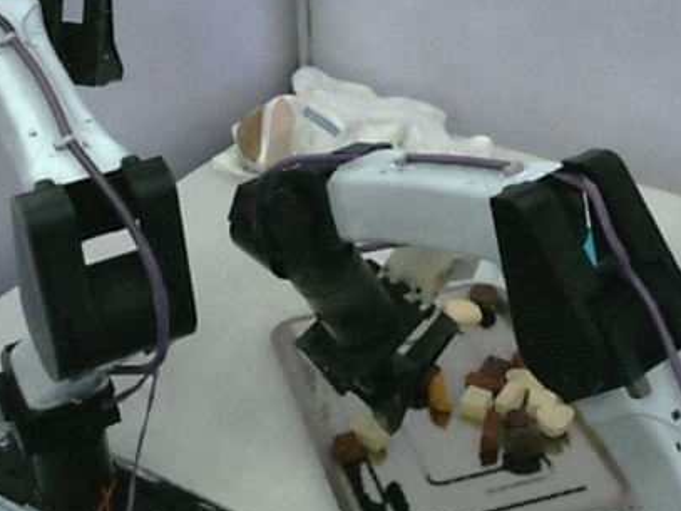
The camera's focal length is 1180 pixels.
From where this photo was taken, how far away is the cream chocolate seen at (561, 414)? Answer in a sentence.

In this image, the depth of the cream chocolate seen at (561, 414) is roughly 106.4 cm.

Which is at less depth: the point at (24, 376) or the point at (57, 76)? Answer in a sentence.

Of the point at (24, 376) and the point at (57, 76), the shallower in depth is the point at (57, 76).

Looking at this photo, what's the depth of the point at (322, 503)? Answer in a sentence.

Looking through the camera, the point at (322, 503) is about 100.6 cm away.

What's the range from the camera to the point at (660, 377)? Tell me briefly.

The point at (660, 377) is at a depth of 67.2 cm.

